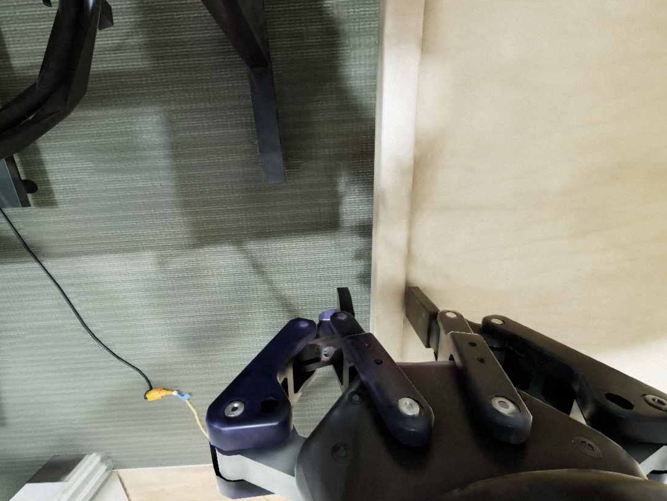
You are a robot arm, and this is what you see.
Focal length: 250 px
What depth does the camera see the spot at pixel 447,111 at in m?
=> Around 0.138 m.
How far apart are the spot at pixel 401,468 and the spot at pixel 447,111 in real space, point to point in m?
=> It's about 0.158 m.
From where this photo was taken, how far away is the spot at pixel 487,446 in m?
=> Estimated at 0.062 m.
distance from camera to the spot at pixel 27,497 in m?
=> 0.925 m from the camera.
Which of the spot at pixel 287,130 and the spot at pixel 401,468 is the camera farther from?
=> That's the spot at pixel 287,130.
